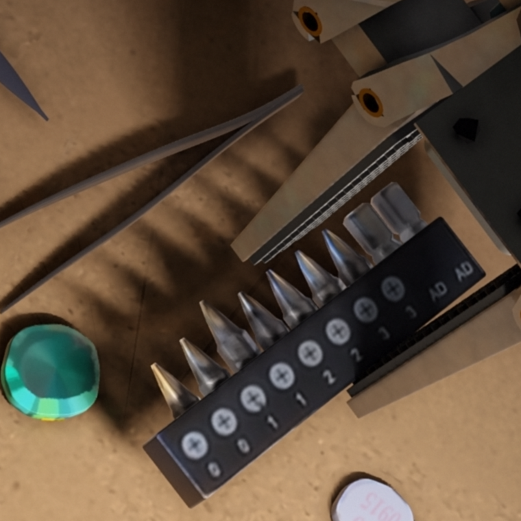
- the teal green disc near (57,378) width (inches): 0.8
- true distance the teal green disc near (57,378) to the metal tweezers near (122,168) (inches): 2.0
